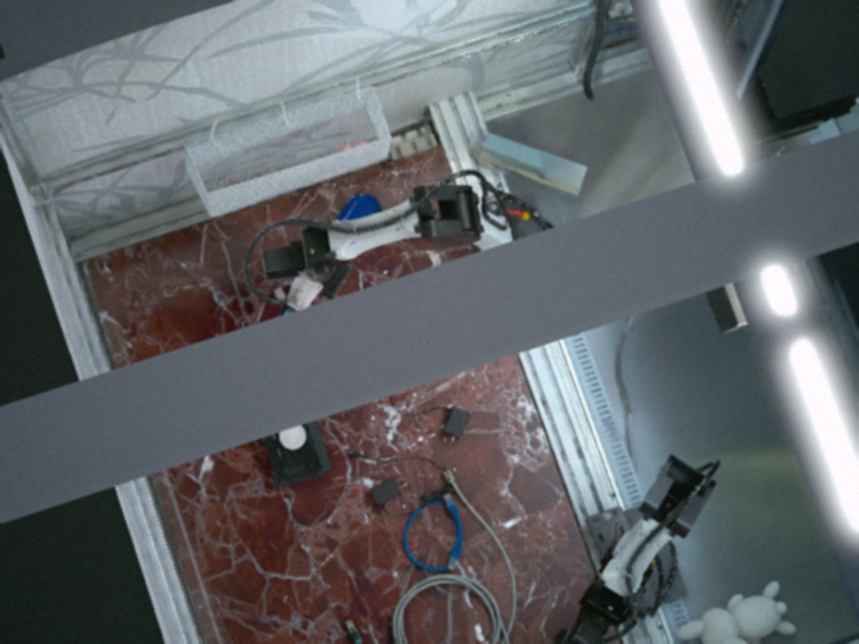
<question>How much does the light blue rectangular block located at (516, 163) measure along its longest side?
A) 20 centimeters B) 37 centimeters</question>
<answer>A) 20 centimeters</answer>
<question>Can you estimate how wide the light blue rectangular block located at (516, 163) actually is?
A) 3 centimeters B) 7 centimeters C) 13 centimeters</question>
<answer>B) 7 centimeters</answer>
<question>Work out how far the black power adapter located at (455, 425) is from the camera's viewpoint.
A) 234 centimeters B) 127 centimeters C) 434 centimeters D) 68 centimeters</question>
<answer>C) 434 centimeters</answer>
